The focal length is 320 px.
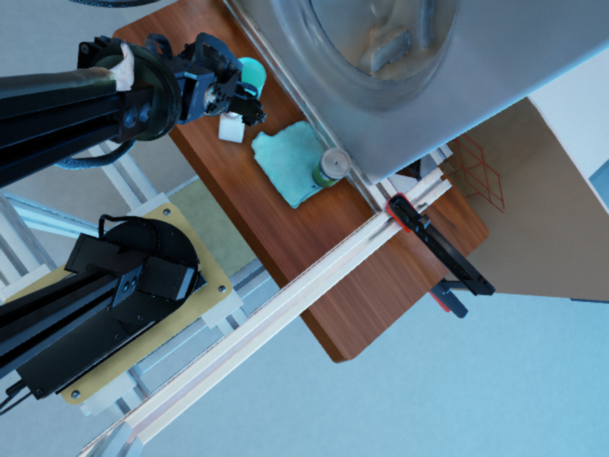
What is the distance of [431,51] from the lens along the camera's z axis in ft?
1.362

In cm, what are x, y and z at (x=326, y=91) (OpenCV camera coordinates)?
(3.1, -18.7, 44.4)

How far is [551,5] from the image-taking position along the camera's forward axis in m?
0.196

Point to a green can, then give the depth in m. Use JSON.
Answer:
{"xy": [333, 158], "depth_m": 0.456}

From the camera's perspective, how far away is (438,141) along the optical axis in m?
0.333

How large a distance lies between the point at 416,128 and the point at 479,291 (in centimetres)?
28.8

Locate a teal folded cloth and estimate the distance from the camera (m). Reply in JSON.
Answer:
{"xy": [300, 149], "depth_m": 0.509}

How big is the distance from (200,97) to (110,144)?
0.258 m

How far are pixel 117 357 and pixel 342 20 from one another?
51.7 centimetres

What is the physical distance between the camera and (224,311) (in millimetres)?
418

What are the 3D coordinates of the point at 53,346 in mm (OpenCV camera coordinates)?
(-244, 114, 316)

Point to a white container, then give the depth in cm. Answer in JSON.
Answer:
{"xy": [233, 132], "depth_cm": 47.0}

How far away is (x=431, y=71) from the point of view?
1.060 feet

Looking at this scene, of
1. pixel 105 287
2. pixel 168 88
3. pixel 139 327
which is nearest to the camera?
pixel 168 88

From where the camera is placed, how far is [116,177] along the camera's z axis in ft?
1.371

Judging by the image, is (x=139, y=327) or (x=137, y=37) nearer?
(x=139, y=327)

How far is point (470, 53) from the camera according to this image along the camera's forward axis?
253mm

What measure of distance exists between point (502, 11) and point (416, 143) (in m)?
0.151

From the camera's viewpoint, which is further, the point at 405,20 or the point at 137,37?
the point at 137,37

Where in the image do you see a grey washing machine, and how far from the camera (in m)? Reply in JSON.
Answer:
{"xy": [469, 88], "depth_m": 0.270}

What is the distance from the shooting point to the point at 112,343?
1.072ft
